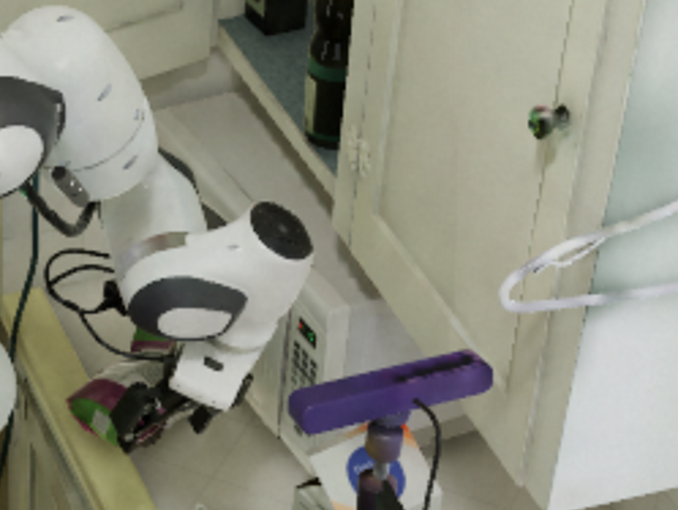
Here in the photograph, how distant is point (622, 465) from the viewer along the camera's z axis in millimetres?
1869

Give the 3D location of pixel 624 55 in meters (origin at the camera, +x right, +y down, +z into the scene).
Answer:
(0.220, -0.153, 1.612)

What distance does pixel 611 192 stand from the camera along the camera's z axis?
5.479 feet

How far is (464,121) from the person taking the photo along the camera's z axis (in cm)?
189.8

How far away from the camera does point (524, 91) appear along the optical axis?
1779 millimetres

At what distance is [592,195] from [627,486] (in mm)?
330

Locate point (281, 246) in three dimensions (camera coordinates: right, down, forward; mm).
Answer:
(-53, -7, 1890)

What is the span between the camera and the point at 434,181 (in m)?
1.980

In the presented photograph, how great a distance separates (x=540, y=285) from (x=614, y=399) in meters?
0.122

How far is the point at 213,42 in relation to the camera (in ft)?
8.281

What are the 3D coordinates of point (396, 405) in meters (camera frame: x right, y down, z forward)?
(0.047, 0.125, 1.716)

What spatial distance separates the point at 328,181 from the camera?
89.49 inches

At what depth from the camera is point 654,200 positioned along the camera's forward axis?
66.74 inches

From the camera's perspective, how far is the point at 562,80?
1.700 m
